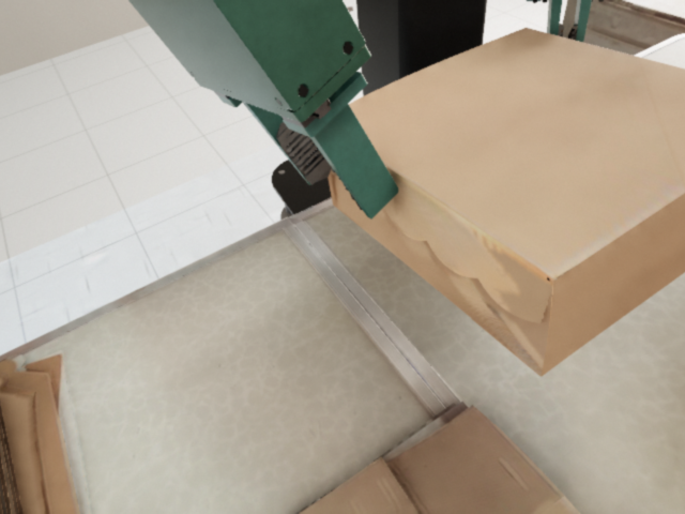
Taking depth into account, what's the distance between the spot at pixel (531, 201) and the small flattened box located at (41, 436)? 0.367 m
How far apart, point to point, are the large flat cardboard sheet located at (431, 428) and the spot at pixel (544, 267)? 0.150 m
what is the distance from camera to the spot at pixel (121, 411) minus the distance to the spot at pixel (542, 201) 0.113 m
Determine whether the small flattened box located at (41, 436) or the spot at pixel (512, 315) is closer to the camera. the spot at pixel (512, 315)
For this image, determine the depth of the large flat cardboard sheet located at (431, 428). 0.336 m
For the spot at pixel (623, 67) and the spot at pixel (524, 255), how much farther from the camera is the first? 0.110 m
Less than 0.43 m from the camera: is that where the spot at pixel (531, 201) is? yes
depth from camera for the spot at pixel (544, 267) 0.235 m
